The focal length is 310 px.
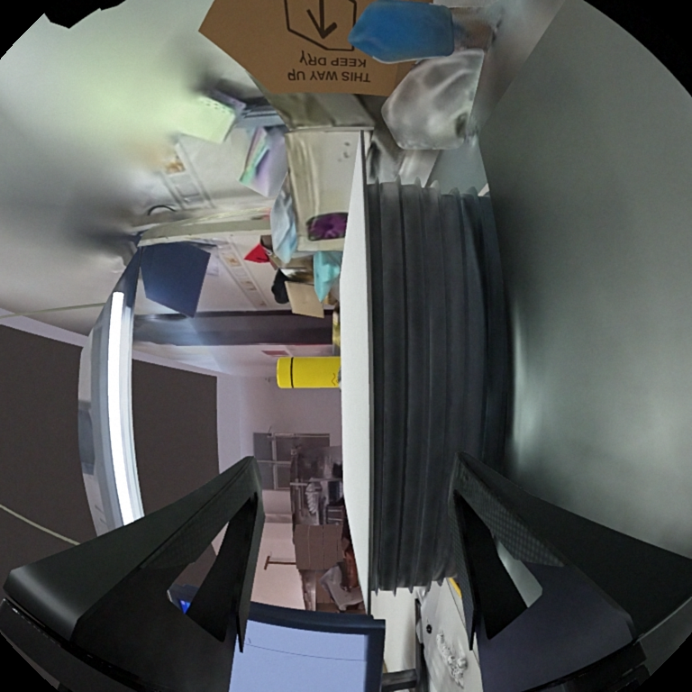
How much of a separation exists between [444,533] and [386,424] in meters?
0.068

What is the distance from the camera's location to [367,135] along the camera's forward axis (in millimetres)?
252

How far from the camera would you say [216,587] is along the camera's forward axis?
64 mm

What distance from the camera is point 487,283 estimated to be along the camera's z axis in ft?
0.408

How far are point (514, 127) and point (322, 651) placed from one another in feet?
1.546

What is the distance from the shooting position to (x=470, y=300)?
125mm

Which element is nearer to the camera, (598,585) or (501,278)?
(598,585)

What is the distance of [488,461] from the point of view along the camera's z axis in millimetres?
125

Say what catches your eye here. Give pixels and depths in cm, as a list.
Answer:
- yellow bottle (307, 375): 58.4 cm
- white rectangular panel (364, 300): 10.4 cm

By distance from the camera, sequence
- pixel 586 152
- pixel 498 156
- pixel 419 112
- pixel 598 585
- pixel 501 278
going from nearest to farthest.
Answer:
pixel 598 585 → pixel 586 152 → pixel 498 156 → pixel 501 278 → pixel 419 112

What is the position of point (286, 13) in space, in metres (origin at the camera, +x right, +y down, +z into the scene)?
(-0.034, -0.187, 0.099)

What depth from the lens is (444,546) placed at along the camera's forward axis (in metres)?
0.127

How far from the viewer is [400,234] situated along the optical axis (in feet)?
0.397

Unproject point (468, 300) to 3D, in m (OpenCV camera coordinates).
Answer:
(0.053, -0.020, 0.126)

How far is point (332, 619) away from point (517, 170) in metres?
0.405

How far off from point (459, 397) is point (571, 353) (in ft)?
0.194

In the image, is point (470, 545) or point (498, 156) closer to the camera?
point (470, 545)

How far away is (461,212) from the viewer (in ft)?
0.401
